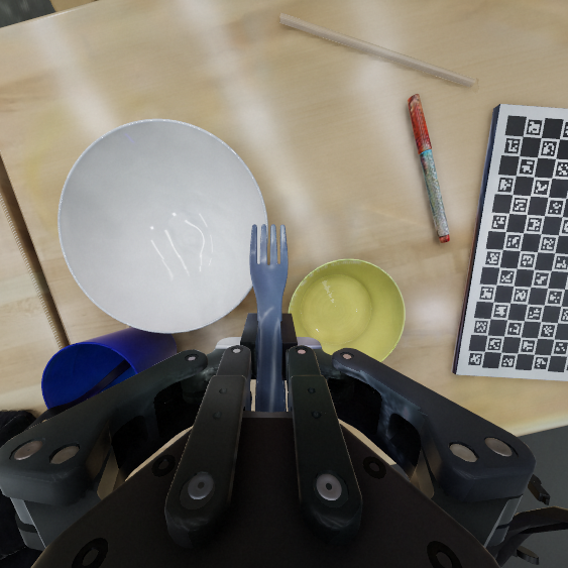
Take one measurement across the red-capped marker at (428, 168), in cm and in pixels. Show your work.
Real span ≈ 15.0 cm
Edge pixels: (413, 95), (442, 236)
Span in the image = √((442 − 413)² + (236 − 95)²) = 144 px
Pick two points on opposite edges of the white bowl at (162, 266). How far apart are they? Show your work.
Real span ≈ 17.9 cm
Edge pixels: (128, 324), (195, 126)
Span in the image = √((195 − 128)² + (324 − 126)²) = 209 px
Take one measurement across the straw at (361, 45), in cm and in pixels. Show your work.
Real span ≈ 22.2 cm
Edge pixels: (277, 16), (479, 87)
Span in the image = √((479 − 277)² + (87 − 16)²) = 214 px
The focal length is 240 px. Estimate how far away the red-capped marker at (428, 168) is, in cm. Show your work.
Depth = focal length × real span / span in the image = 240 × 15.0 / 144 = 25.0 cm
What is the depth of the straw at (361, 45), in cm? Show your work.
Depth = focal length × real span / span in the image = 240 × 22.2 / 214 = 24.9 cm
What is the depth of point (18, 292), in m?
0.281
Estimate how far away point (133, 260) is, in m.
0.245
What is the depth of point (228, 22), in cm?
24.7
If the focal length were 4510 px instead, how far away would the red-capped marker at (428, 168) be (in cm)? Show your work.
Depth = focal length × real span / span in the image = 4510 × 15.0 / 144 = 469.8 cm
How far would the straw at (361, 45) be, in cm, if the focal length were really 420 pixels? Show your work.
Depth = focal length × real span / span in the image = 420 × 22.2 / 214 = 43.6 cm
